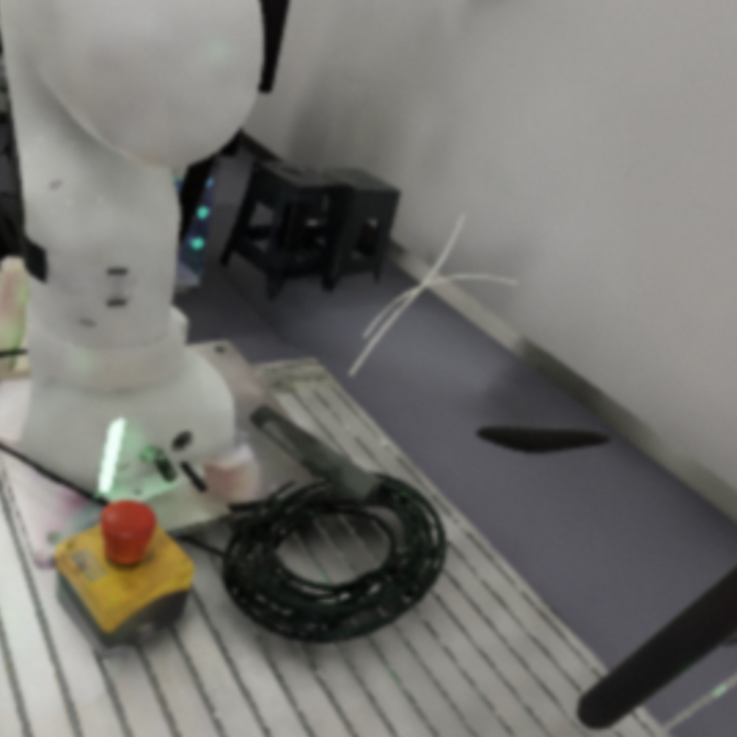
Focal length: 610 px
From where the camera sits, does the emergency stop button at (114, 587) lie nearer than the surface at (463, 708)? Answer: Yes
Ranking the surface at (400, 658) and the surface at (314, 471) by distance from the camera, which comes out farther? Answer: The surface at (314, 471)
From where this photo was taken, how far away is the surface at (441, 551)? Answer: 56.7 cm
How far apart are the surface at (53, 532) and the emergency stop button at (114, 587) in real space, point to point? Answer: 10.2 cm
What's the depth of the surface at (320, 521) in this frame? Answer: 58.5 cm
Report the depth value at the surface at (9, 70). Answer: 40.3 cm
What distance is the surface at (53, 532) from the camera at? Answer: 43.4 cm
